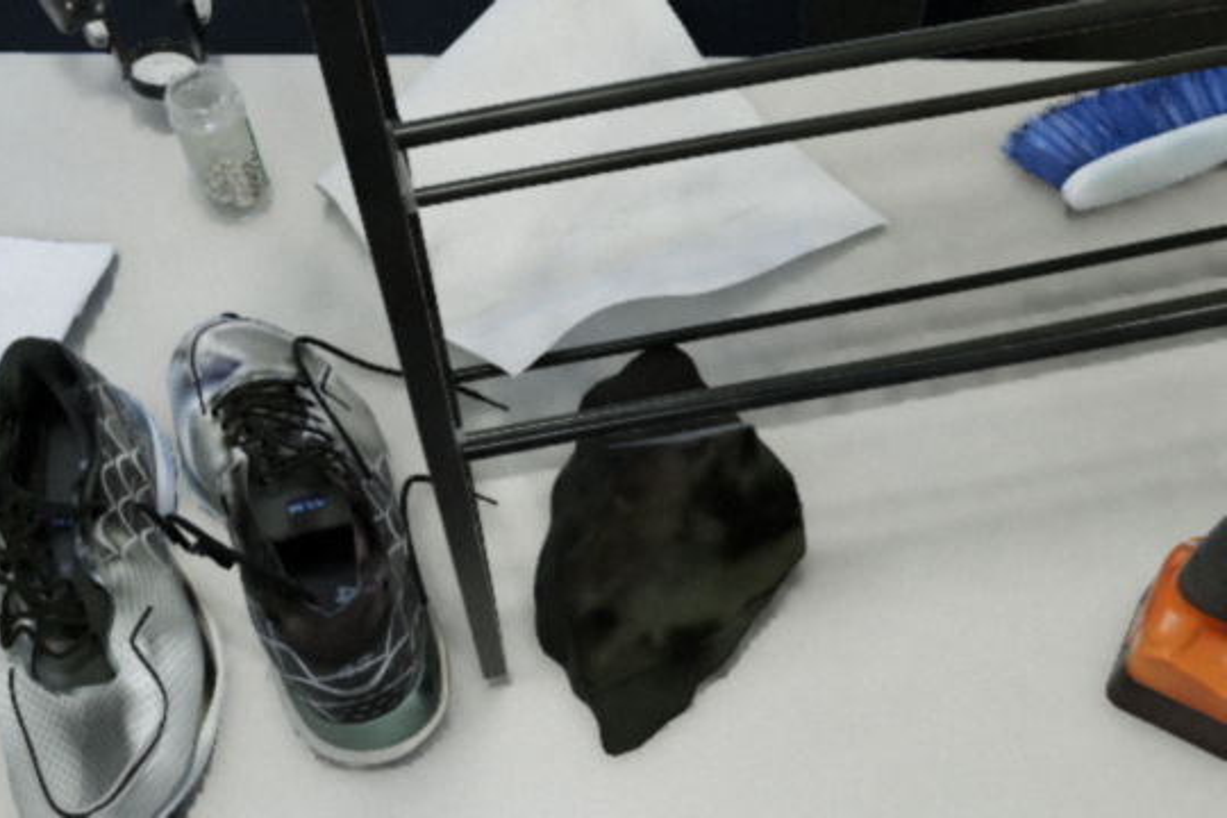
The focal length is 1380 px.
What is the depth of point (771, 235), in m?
0.86
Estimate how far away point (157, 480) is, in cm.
79.5
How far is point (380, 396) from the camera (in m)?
0.84
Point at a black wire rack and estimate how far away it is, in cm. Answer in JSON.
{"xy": [396, 216], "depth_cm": 42.3}
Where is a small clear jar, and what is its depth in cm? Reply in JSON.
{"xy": [221, 185], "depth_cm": 89.7}
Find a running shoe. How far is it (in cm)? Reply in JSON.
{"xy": [239, 432], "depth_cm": 73.2}
